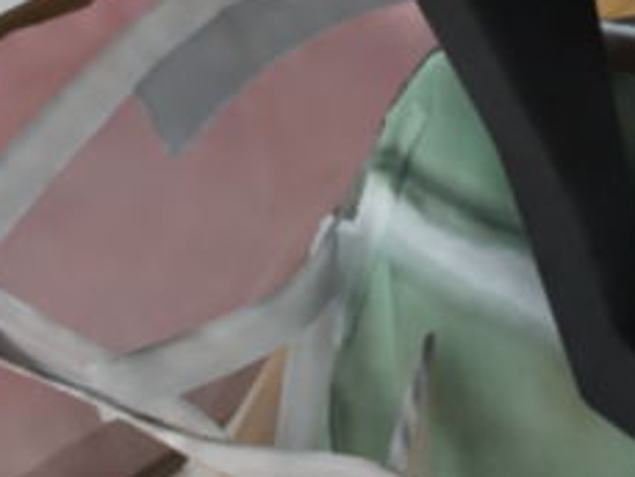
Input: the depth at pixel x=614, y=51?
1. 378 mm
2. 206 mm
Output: 2
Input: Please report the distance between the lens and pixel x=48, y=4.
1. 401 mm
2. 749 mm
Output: 1
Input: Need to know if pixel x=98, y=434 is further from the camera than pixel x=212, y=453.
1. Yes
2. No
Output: 1
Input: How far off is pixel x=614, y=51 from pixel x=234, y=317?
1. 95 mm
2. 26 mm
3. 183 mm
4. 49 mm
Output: 4
